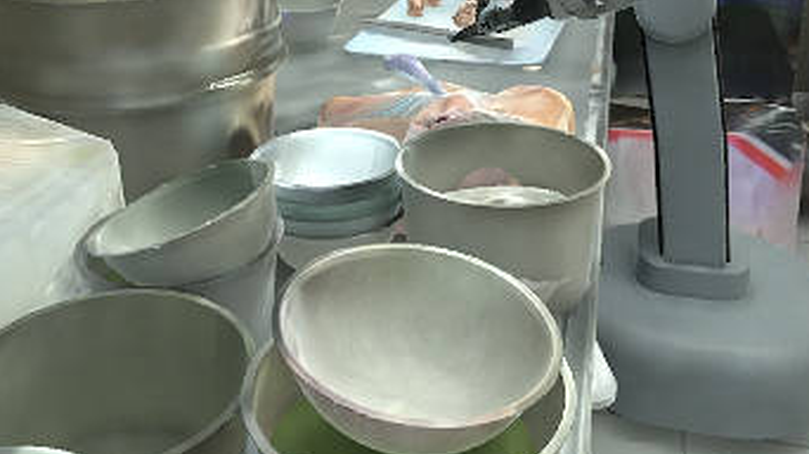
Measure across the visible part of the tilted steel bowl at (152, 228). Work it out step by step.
Physical span ≈ 13.9 cm
Opposite edges: (108, 263), (274, 197)
Span in pixels = √((274 - 108)² + (263 - 197)²) = 179 px
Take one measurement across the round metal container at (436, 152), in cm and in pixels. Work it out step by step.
Physical span ≈ 17.7 cm
Opposite edges: (402, 190), (596, 230)
Span in pixels = √((596 - 402)² + (230 - 190)²) = 198 px
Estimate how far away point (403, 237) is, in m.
0.986
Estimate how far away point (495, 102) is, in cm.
102.7
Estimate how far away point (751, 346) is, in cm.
175.5
